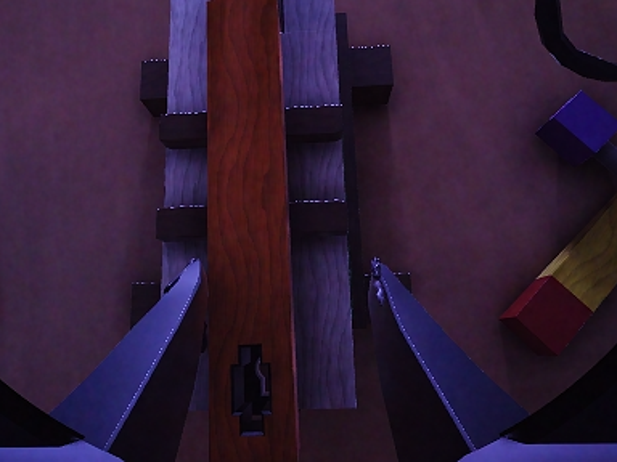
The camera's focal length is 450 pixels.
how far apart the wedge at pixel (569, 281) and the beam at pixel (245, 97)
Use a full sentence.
In the real scene, the wedge at pixel (569, 281) and the beam at pixel (245, 97) are separated by 18.4 centimeters, point to point.
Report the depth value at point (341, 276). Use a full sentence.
The z-distance from the camera to point (341, 276) is 17.0 centimeters.
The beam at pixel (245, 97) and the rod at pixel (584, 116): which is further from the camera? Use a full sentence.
Of the beam at pixel (245, 97) and the rod at pixel (584, 116), the camera is farther from the rod.
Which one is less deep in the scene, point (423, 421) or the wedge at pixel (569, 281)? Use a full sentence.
Between the wedge at pixel (569, 281) and point (423, 421), the nearer to the camera turns out to be point (423, 421).
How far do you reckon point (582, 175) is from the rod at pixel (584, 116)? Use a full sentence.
The actual distance between point (582, 175) and the rod at pixel (584, 116) is close to 3.3 centimeters.
